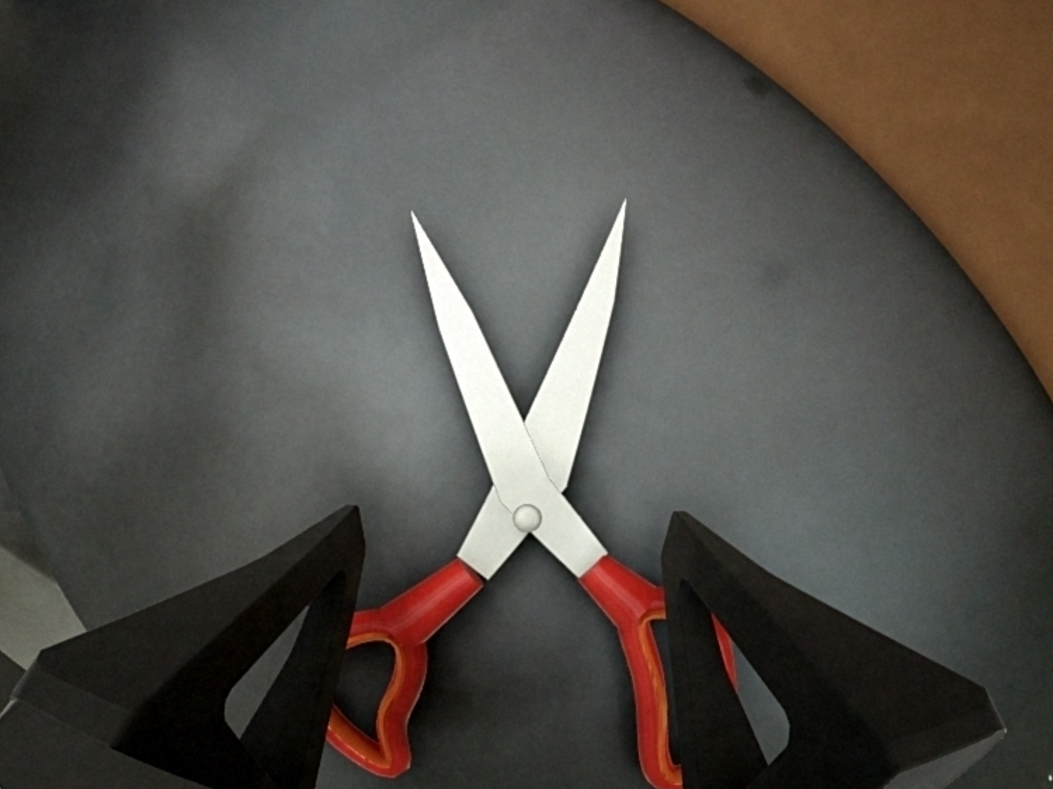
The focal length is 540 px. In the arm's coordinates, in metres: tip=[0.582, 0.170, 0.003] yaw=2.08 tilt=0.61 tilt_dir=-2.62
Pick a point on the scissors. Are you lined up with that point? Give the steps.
Scissors: at (542, 463)
Going straight down, the gripper lands at: (513, 526)
Error right in the image ≈ 0.006 m
Error up in the image ≈ 0.015 m
Image right, in the arm's axes = (cos(yaw), sin(yaw)) = (cos(2.08), sin(2.08)) = (-0.487, 0.873)
Image up, in the arm's axes = (-sin(yaw), cos(yaw)) = (-0.873, -0.487)
Move = error right × image right + error up × image up = 0.006 × (-0.487, 0.873) + 0.015 × (-0.873, -0.487) = (-0.016, -0.002) m
Goal = tip + move = (0.582, 0.170) + (-0.016, -0.002) = (0.566, 0.168) m
Length of the move = √((-0.016)² + (-0.002)²) = 0.016 m
Lined up (within 0.02 m)? 0.016 < 0.02, so yes
